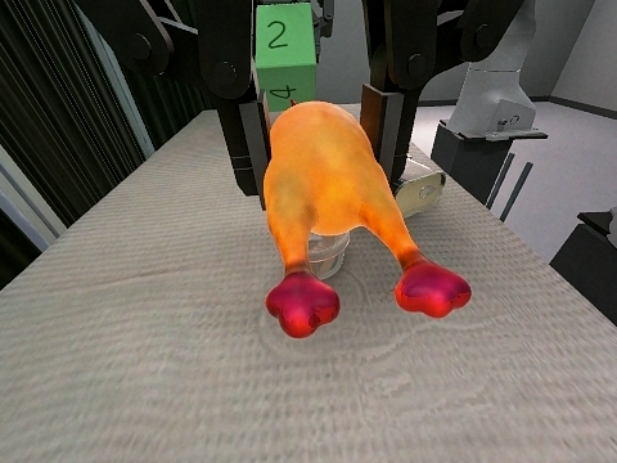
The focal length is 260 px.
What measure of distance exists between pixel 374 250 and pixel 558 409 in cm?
20.1

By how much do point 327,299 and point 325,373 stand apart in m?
0.187

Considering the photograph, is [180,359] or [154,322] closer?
[180,359]

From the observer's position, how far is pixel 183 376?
0.212 m

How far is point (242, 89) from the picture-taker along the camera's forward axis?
0.227 feet

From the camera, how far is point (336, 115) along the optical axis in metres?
0.082

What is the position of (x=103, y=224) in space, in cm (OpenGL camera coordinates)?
(-29.4, 1.0, -39.4)

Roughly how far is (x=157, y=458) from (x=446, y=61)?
0.853ft

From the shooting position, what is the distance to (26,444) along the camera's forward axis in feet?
0.610

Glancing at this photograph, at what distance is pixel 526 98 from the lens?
0.581 metres

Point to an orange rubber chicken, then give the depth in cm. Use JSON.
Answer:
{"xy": [315, 154], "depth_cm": 7.4}

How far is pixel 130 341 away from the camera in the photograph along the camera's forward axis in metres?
0.241

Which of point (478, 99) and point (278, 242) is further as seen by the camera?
point (478, 99)

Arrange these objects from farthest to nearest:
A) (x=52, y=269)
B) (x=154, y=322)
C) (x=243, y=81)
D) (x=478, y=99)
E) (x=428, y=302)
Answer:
1. (x=478, y=99)
2. (x=52, y=269)
3. (x=154, y=322)
4. (x=243, y=81)
5. (x=428, y=302)

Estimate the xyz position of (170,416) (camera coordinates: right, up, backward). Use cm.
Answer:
(-9.7, -13.2, -19.1)

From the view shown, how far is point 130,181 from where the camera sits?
503 mm

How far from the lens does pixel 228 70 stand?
0.065 m

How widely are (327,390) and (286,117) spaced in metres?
0.194
